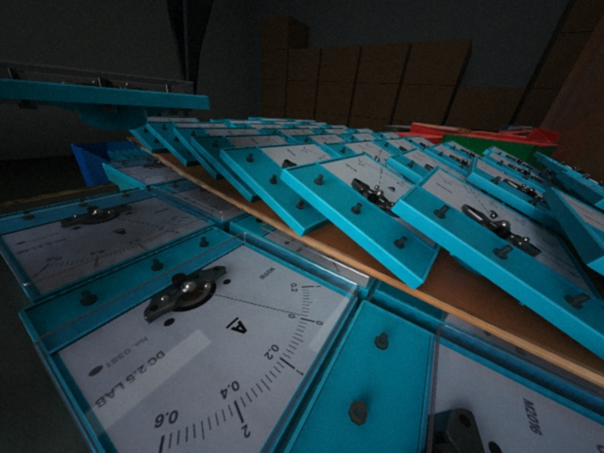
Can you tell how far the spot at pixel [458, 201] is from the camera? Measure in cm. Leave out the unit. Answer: 13.1
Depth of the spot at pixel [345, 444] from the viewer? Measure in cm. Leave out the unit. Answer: 6.3
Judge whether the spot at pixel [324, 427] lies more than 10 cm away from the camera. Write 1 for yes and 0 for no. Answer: 0
